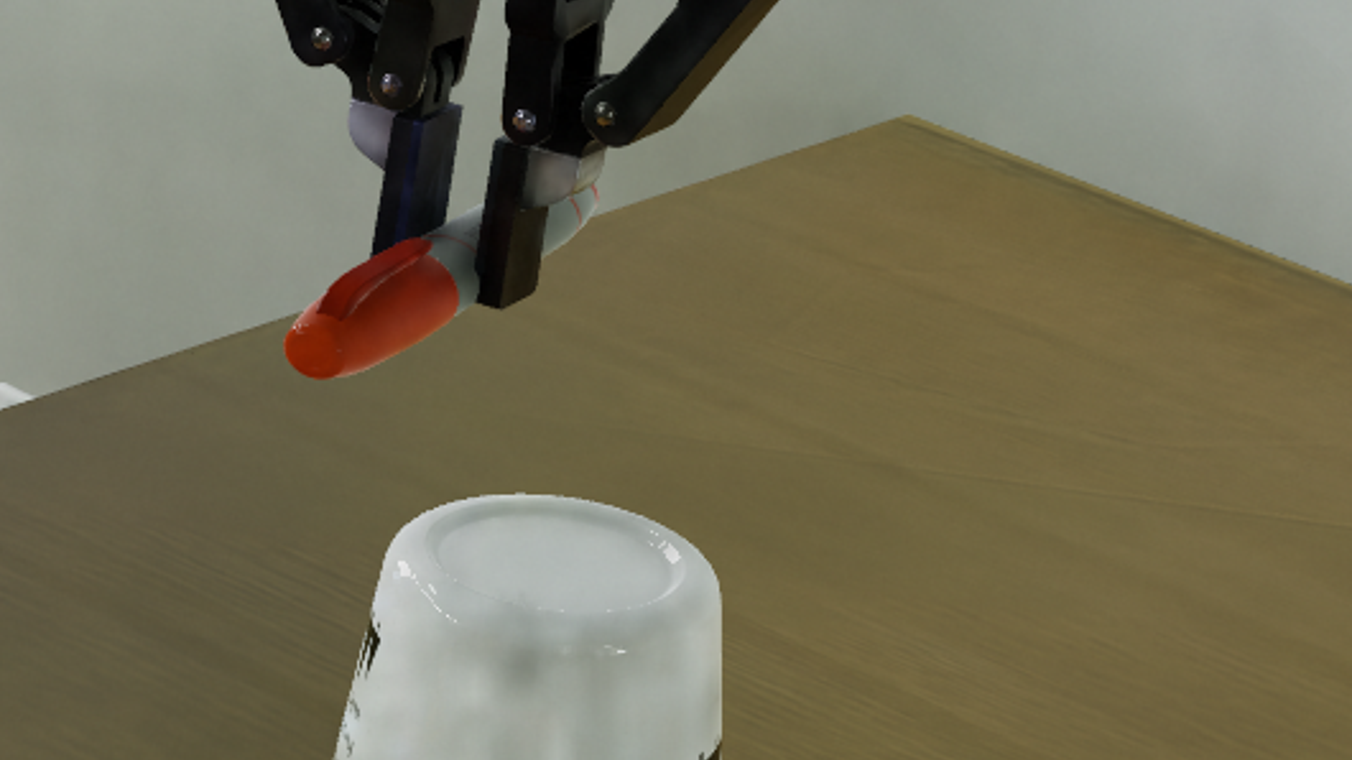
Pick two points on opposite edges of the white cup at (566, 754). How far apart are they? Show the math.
Real span ~ 8.6 cm
Edge pixels: (334, 754), (721, 754)
Span in the image = 721 - 334 = 387 px
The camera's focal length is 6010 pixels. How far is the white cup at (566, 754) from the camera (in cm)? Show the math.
Distance from the camera = focal length * real span / span in the image = 6010 * 8.6 / 387 = 133.6 cm
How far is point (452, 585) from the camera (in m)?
1.305
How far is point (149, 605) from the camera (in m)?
1.488
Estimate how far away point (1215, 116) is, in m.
1.812
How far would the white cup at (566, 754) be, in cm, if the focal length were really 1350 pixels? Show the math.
Distance from the camera = focal length * real span / span in the image = 1350 * 8.6 / 387 = 30.0 cm
